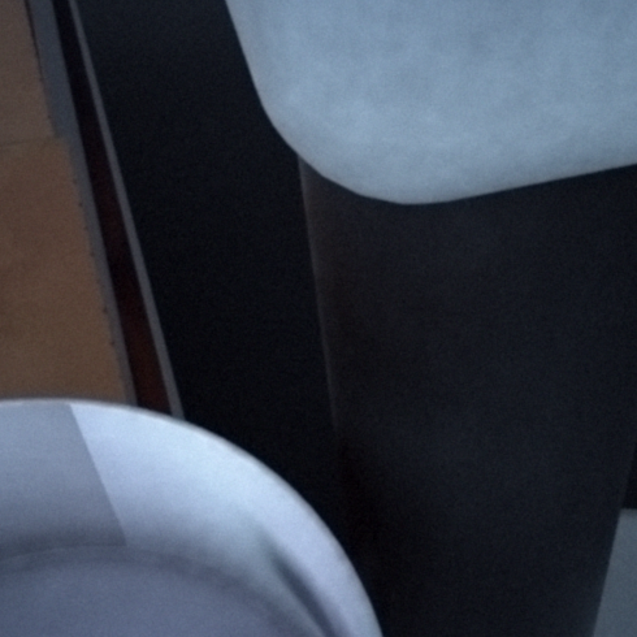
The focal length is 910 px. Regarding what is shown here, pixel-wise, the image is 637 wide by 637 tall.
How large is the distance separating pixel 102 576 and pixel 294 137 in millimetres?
114

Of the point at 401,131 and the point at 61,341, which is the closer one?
the point at 401,131

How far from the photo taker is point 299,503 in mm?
169

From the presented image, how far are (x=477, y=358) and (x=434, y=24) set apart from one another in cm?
12.8

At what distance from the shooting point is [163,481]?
0.667 ft

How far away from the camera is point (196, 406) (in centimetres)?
143.0

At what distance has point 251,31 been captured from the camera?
0.201m

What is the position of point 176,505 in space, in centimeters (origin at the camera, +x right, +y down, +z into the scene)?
(-3.2, 4.2, 20.8)

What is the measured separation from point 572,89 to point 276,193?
66.35 inches

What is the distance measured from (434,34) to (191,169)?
1815 mm

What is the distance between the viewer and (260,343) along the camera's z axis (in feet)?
4.999

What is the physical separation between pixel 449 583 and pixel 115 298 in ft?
1.202

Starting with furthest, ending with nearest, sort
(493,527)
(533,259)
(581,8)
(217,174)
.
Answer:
1. (217,174)
2. (493,527)
3. (533,259)
4. (581,8)

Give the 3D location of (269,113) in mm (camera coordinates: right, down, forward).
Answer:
(-11, -47, 213)

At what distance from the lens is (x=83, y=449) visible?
203 mm

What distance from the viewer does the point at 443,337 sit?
278 millimetres

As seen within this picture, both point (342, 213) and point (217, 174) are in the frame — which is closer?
point (342, 213)

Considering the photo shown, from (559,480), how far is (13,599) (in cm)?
19.1

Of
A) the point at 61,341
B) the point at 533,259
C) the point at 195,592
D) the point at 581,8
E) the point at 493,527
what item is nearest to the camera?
the point at 581,8

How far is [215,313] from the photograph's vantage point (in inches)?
62.69

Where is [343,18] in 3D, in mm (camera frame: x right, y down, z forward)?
(5, -57, 178)

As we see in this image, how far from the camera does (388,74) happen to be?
18.2 cm

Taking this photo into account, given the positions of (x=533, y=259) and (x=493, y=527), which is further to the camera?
(x=493, y=527)
